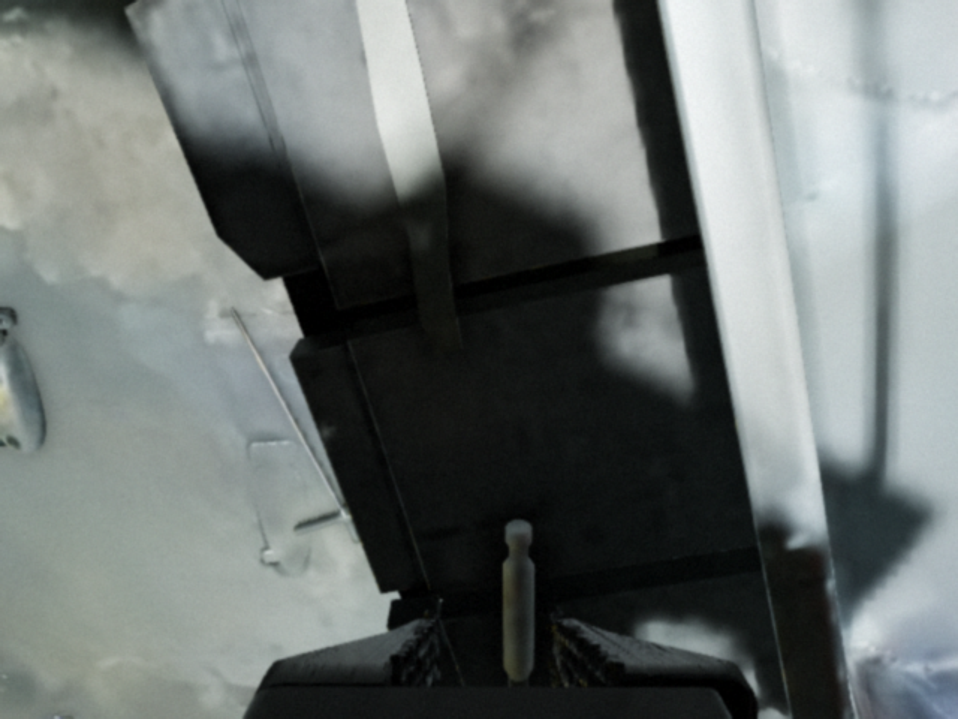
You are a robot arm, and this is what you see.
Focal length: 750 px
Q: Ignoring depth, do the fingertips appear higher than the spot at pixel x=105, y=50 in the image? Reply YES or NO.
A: NO.
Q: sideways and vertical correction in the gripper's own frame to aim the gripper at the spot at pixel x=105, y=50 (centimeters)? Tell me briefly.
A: Shift 22.0 cm to the left and 21.6 cm up.
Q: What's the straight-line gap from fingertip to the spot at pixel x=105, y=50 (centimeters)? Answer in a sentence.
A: The gap between the jaw tips and the spot at pixel x=105, y=50 is about 41.2 cm.
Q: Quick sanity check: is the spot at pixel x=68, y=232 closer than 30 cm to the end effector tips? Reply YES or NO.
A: NO
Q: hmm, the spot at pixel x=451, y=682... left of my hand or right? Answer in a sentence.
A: In the photo, the spot at pixel x=451, y=682 is found to the left of the gripper.
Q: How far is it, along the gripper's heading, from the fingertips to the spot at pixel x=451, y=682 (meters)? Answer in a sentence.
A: The approach depth from the fingertips to the spot at pixel x=451, y=682 is about 0.023 m.
